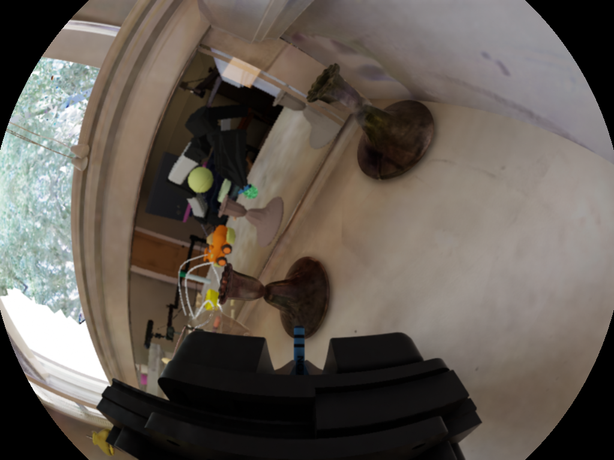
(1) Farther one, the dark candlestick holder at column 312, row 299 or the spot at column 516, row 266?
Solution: The dark candlestick holder at column 312, row 299.
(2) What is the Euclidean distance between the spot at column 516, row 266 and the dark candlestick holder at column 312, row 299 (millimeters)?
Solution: Around 175 millimeters.
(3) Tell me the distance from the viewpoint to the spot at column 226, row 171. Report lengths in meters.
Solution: Around 0.230 meters.
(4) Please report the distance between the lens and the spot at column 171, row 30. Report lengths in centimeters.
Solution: Around 11.9 centimeters.
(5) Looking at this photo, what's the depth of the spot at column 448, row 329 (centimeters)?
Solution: Around 10.4 centimeters.
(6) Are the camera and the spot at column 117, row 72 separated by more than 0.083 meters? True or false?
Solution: True.
